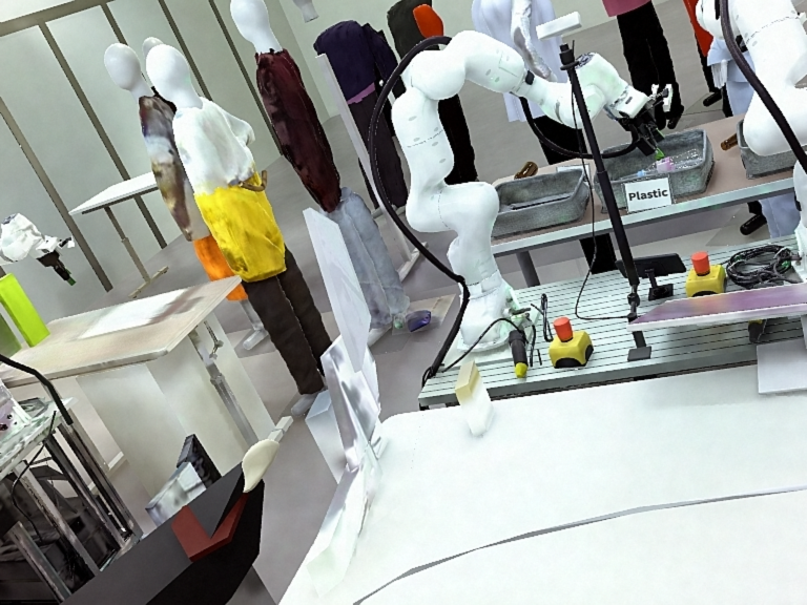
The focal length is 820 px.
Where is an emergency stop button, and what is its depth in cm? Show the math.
Location: (571, 347)
Endpoints: (571, 325), (571, 367)
Span in pixels = 367 - 325 = 42 px
Real span ≈ 9.5 cm
Distance = focal length · real span / span in pixels = 820 · 9.5 / 42 = 185.5 cm
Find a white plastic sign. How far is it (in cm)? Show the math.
Location: (642, 190)
Endpoints: (624, 199), (671, 188)
Span in pixels = √((671 - 624)² + (199 - 188)²) = 48 px
Real span ≈ 12.1 cm
Distance = focal length · real span / span in pixels = 820 · 12.1 / 48 = 206.7 cm
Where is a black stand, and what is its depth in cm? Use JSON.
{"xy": [654, 271], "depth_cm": 195.5}
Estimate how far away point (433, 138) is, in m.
1.927
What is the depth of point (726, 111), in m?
3.484
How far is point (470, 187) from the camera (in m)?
1.964
